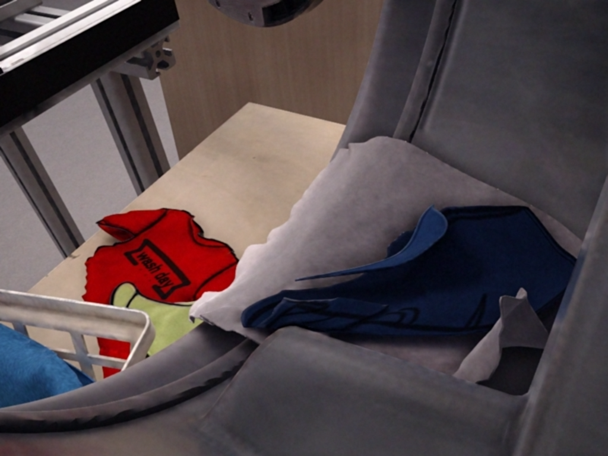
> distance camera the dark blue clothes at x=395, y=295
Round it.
16 cm
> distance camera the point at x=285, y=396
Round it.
10 cm
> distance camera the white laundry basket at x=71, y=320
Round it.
23 cm
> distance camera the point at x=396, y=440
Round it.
9 cm
